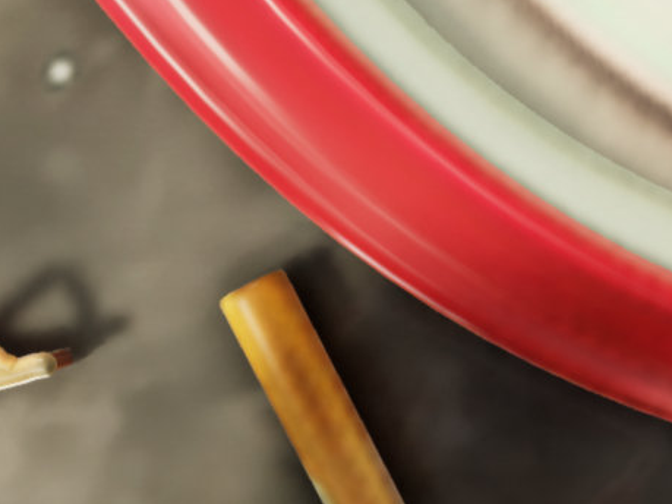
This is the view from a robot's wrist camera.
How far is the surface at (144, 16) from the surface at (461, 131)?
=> Around 1.3 in.
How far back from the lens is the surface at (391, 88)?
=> Around 2.8 in.
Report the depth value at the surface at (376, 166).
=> Around 2.9 in.
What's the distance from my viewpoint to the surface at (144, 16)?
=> Around 2.9 in.
